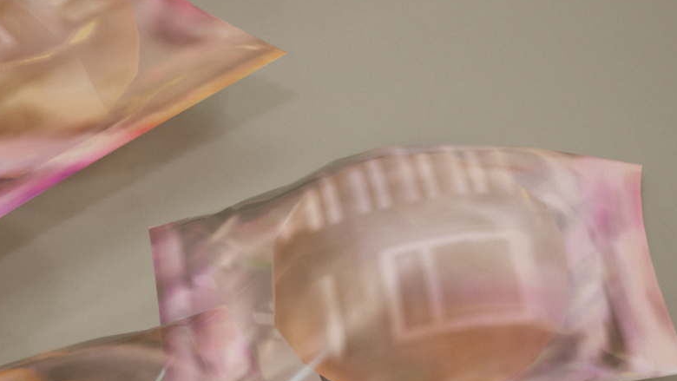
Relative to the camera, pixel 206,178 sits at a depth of 52.0cm.
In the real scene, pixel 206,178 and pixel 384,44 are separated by 5.4cm, point to point.
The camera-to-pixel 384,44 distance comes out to 55.0cm.
